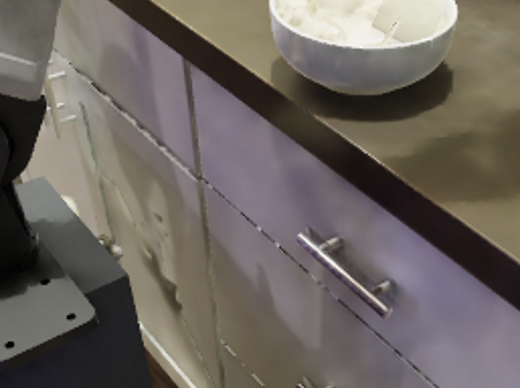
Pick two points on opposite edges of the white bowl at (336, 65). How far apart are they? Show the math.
Physical span ≈ 15.2 cm
Edge pixels: (273, 31), (452, 31)
Apparent span = 452 - 273 = 179 px
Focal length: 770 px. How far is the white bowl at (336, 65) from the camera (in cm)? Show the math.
Depth = focal length · physical span / apparent span = 770 · 15.2 / 179 = 65.4 cm
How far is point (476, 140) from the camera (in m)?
0.652
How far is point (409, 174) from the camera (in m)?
0.614
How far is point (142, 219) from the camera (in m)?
1.208
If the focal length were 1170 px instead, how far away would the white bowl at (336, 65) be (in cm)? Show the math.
Depth = focal length · physical span / apparent span = 1170 · 15.2 / 179 = 99.4 cm
